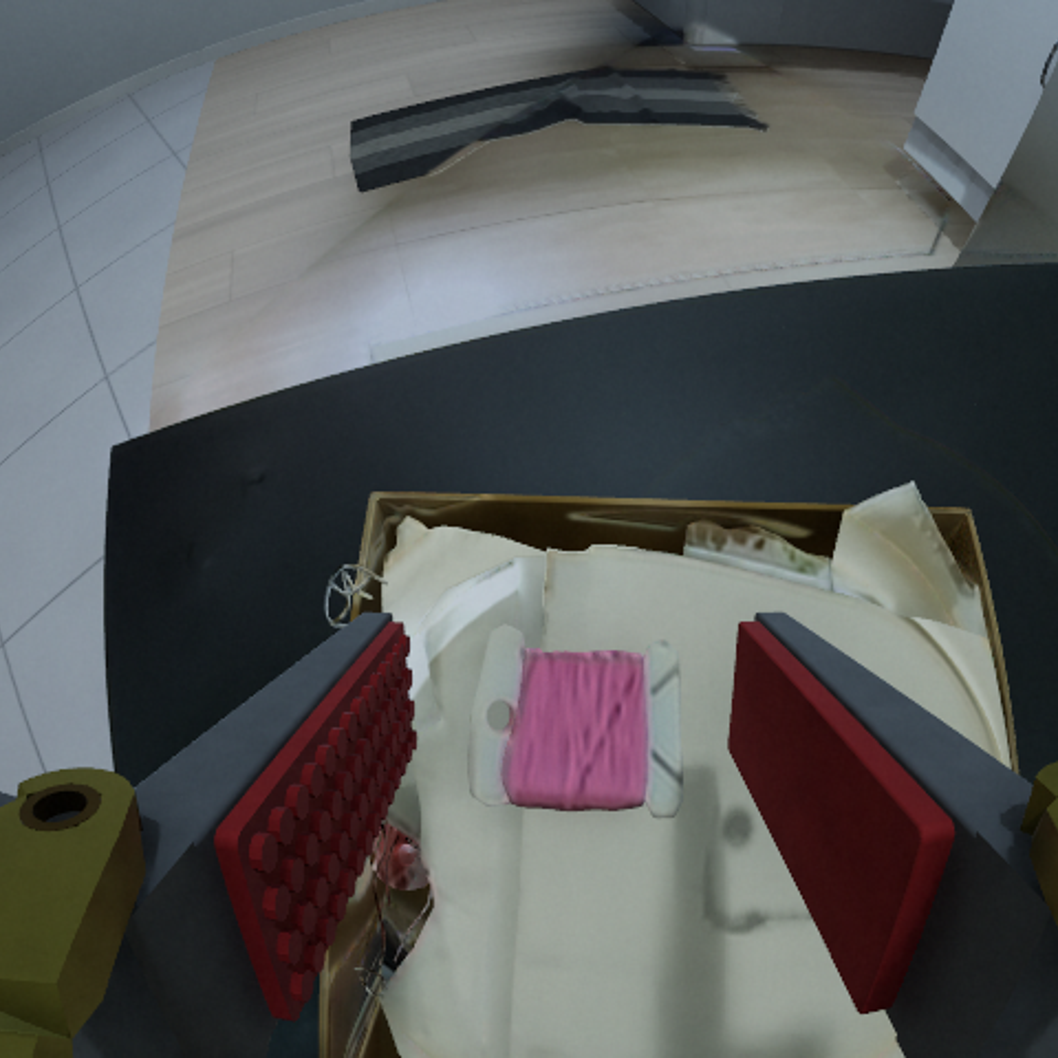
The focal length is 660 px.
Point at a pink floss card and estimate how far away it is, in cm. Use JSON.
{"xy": [616, 732], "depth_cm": 12.2}
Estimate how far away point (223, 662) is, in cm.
18.6
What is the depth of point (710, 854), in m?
0.113
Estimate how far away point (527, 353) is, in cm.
23.9
